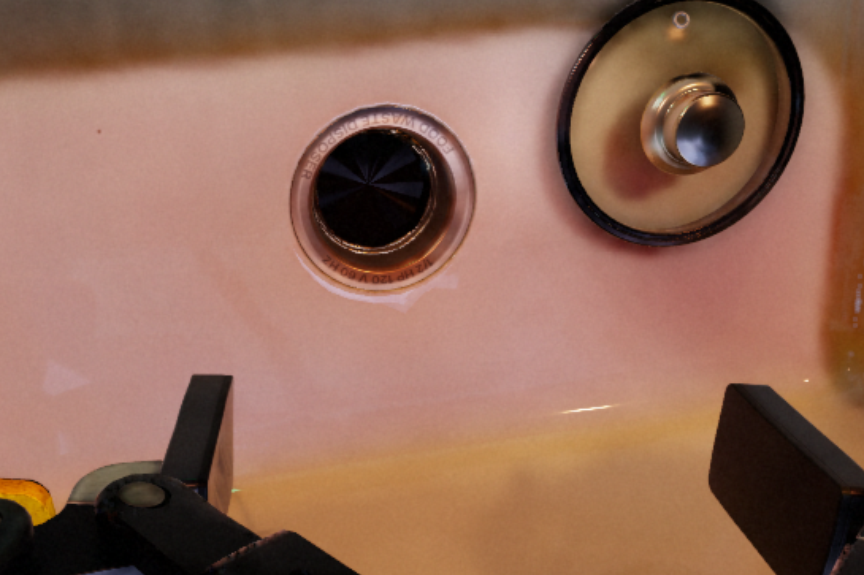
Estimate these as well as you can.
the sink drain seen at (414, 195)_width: 11 cm
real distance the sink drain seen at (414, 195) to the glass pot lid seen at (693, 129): 18 cm
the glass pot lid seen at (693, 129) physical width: 15 cm
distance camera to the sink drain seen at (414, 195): 60 cm
